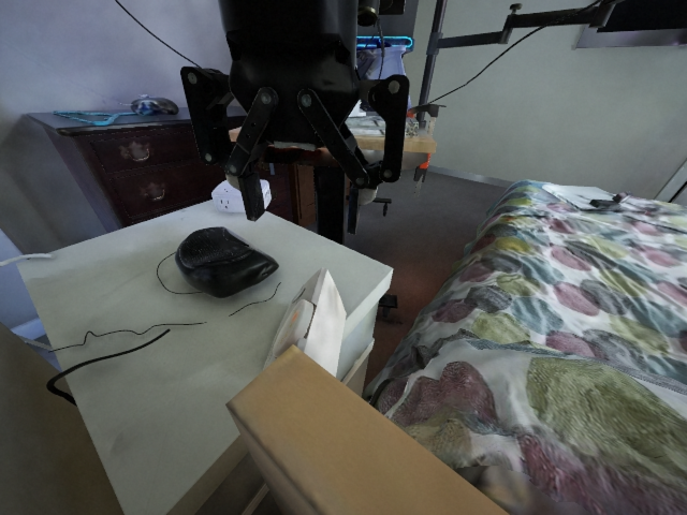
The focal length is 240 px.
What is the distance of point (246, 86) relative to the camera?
0.15 m

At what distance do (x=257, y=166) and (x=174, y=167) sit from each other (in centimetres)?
38.4

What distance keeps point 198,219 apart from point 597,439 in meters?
0.64

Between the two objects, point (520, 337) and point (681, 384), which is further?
point (520, 337)

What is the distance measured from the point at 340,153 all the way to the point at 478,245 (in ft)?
3.49

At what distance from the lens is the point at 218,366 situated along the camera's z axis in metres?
0.25

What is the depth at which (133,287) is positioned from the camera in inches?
13.25

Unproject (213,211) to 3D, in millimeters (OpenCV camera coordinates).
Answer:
(-280, -98, 522)

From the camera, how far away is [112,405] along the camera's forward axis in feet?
0.72

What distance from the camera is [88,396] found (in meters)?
0.22

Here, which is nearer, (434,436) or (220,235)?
(434,436)

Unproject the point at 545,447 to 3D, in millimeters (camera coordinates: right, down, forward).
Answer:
(170, 160, 204)

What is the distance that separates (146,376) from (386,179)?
292 mm

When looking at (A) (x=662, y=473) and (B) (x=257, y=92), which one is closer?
(B) (x=257, y=92)

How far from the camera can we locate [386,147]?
15.2cm

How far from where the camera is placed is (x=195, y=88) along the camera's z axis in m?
0.15

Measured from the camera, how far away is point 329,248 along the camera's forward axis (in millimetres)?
428
